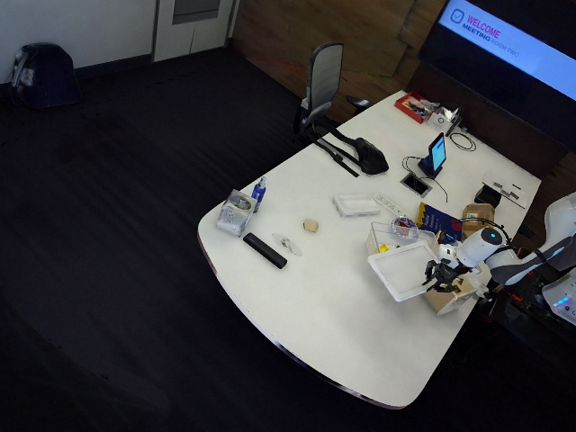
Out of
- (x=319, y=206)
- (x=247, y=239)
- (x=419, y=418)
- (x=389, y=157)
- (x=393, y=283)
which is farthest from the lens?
(x=389, y=157)

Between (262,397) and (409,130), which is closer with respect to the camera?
(262,397)

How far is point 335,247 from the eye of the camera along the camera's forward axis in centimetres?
189.1

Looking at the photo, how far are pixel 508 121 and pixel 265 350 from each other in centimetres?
224.8

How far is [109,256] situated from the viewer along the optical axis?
2373 mm

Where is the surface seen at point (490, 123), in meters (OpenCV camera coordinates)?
(1.439, -0.654, 3.020)

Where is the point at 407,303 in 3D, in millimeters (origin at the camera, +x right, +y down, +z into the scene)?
(504, 371, 1798)

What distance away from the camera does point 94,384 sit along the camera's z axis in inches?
75.10

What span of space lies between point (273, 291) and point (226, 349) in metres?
0.761

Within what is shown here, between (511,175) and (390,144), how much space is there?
3.024ft

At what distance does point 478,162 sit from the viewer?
9.419 ft

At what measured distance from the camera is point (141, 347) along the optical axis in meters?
2.084

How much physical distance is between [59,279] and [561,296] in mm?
2325

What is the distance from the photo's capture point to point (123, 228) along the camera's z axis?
253.1 cm

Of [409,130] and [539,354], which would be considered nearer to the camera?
[539,354]

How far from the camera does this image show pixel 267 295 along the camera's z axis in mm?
1606

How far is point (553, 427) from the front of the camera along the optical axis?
2521 mm
